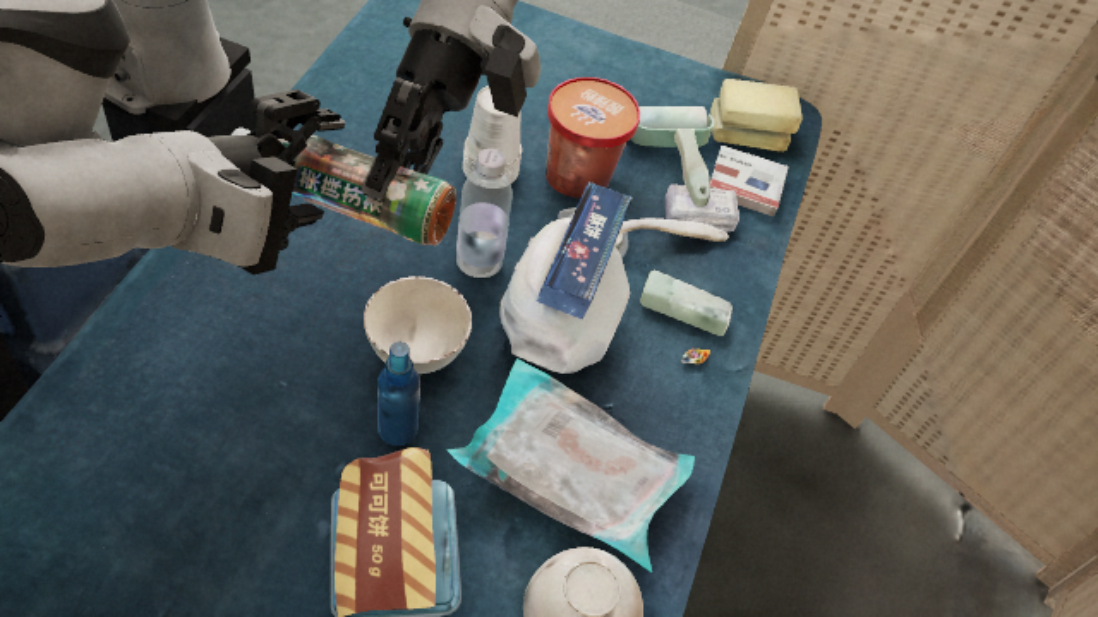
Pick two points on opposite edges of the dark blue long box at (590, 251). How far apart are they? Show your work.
True size ≈ 5.2 cm
Endpoints: (562, 241), (609, 259)
Size in pixels = √((609 - 562)² + (259 - 241)²) = 50 px
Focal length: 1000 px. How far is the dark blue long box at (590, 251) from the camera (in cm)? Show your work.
Depth = focal length × true size / size in pixels = 1000 × 5.2 / 50 = 104.0 cm
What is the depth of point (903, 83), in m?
1.49
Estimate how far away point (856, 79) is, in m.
1.50
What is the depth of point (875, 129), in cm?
156.2
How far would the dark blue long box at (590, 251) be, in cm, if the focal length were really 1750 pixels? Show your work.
Depth = focal length × true size / size in pixels = 1750 × 5.2 / 50 = 182.0 cm
